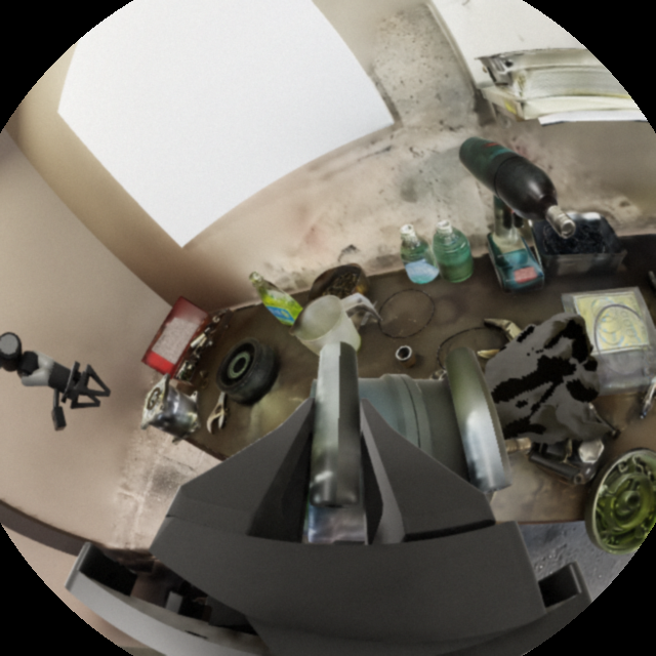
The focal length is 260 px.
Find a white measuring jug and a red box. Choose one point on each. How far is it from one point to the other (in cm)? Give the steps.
White measuring jug: at (326, 316), depth: about 45.6 cm
Red box: at (182, 314), depth: about 79.5 cm
Difference in the image plane: about 48.8 cm
Depth difference = 79.5 - 45.6 = 33.9 cm
Distance = sqrt(difference in the image plane^2 + depth difference^2) = sqrt(48.8^2 + 33.9^2) = 59.4 cm
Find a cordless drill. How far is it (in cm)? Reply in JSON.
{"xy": [499, 162], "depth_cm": 19.3}
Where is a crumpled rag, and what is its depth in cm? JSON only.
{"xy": [534, 382], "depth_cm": 19.4}
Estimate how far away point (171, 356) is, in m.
0.736
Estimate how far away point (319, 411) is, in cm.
10.7
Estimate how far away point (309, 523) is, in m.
0.100
